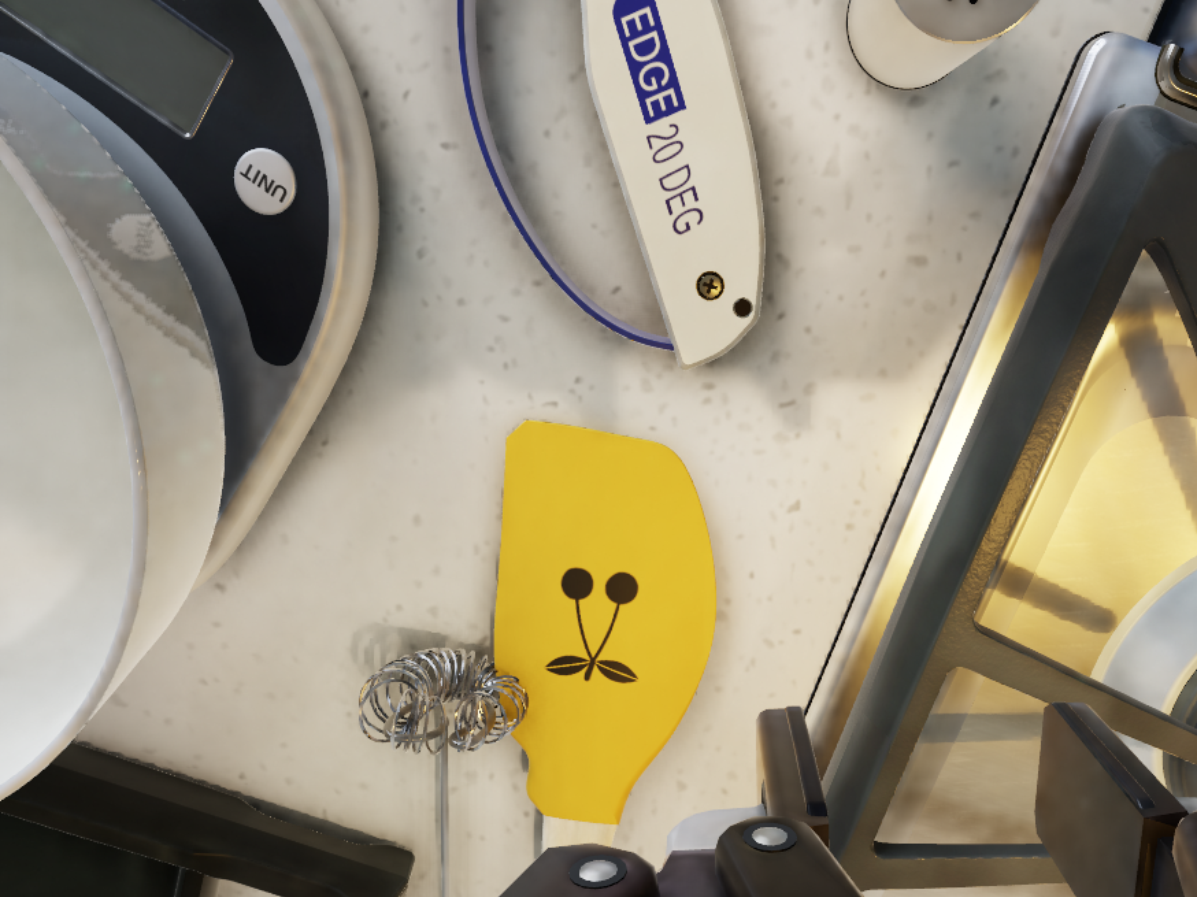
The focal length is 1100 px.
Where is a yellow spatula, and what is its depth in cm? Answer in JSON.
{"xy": [638, 634], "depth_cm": 31.1}
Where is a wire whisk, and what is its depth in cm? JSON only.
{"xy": [436, 692], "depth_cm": 30.4}
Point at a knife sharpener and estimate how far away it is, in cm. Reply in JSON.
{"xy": [673, 91], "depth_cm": 26.1}
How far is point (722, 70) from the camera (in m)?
0.26
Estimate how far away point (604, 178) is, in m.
0.28
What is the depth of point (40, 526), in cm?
27.2
